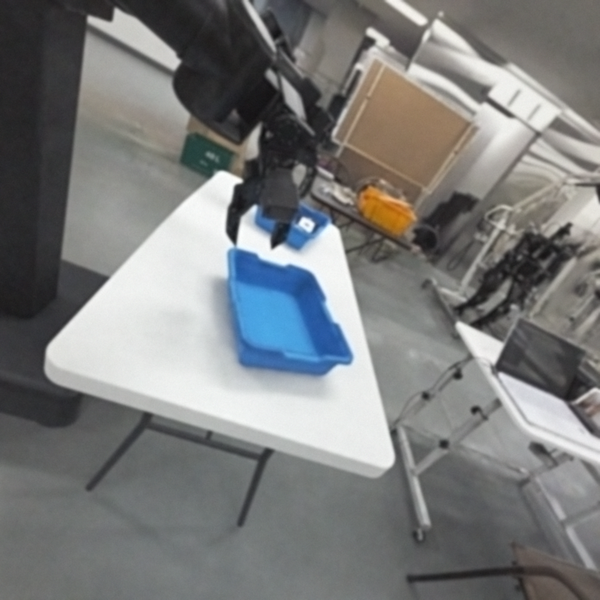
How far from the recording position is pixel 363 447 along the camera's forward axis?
577 millimetres

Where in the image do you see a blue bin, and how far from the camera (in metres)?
[272,307], 0.778 metres

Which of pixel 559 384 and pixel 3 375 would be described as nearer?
pixel 3 375

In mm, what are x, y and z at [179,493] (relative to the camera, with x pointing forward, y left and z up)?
(1079, 403, -645)

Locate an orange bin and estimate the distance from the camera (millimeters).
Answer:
(372, 198), 1989 millimeters

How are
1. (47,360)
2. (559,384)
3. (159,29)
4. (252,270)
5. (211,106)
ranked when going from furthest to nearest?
1. (559,384)
2. (252,270)
3. (47,360)
4. (211,106)
5. (159,29)

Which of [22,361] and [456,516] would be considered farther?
[456,516]

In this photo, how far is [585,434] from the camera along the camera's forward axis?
115.5 cm

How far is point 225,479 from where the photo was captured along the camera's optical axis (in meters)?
1.19

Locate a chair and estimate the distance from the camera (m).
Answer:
[535, 578], 0.926 m

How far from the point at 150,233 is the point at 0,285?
4.398ft

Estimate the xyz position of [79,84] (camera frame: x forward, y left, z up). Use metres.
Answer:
(0.778, 0.530, 0.519)

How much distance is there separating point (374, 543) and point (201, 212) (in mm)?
1374

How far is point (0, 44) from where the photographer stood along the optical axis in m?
0.63

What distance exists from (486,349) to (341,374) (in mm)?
986

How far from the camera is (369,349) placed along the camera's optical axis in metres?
2.35

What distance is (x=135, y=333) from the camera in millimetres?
539

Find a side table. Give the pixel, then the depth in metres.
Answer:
(393, 238), 2.060 metres

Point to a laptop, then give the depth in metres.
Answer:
(524, 355), 1.253 metres

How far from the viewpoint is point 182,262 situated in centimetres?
75.4

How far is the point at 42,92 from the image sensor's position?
68.1 cm

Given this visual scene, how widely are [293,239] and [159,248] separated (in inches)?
18.35
